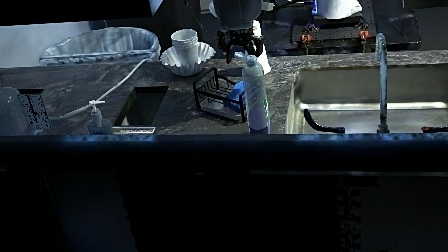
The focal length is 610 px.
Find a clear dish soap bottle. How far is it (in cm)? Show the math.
Pixel: (259, 116)
Edges: (245, 100), (266, 97)
Size in the image = sqrt((266 - 245)^2 + (100 - 97)^2) = 21 px
Actual size: about 5.7 cm
Depth = focal length * actual size / size in the image = 610 * 5.7 / 21 = 165.6 cm
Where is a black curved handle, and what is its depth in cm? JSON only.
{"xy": [329, 130], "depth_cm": 159.1}
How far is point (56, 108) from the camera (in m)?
2.044
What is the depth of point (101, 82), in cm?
215.2
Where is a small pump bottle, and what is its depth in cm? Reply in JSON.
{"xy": [93, 129], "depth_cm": 172.0}
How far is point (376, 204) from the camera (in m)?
1.585
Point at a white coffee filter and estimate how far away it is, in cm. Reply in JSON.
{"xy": [173, 60], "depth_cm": 215.8}
